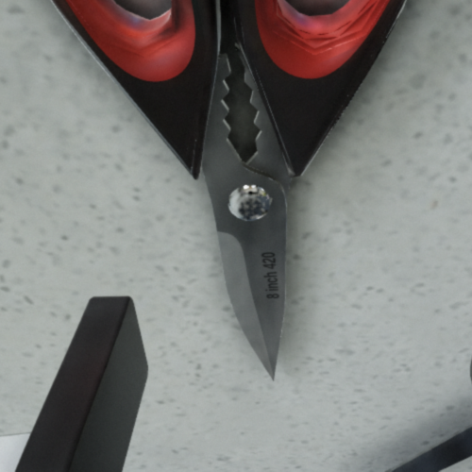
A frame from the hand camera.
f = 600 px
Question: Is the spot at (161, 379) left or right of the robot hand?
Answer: left

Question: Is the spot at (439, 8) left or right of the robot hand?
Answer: right

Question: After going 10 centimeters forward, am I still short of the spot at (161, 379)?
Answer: no

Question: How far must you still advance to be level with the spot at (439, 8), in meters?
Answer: 0.066

